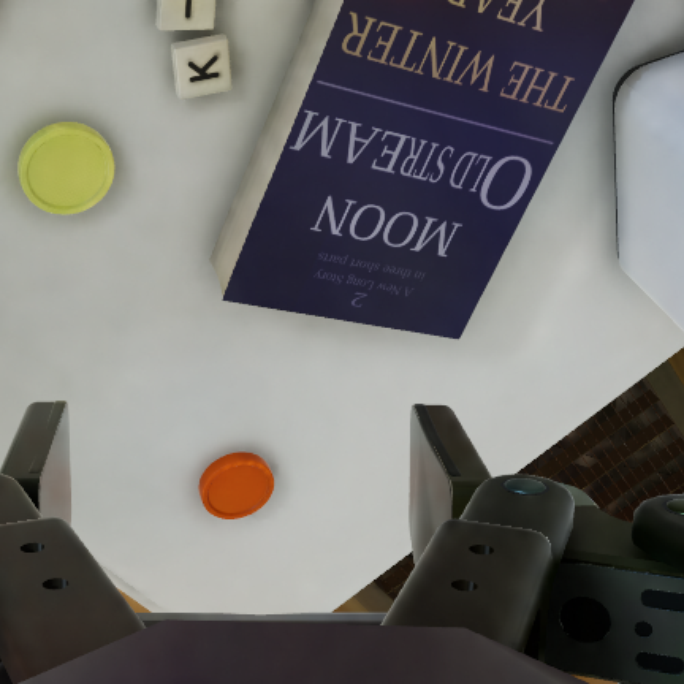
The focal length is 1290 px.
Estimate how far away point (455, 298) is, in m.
0.494
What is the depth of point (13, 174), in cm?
44.8
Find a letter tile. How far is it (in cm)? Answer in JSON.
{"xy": [206, 59], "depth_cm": 43.6}
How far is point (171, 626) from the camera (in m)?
0.072
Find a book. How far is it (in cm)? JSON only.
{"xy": [399, 117], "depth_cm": 44.2}
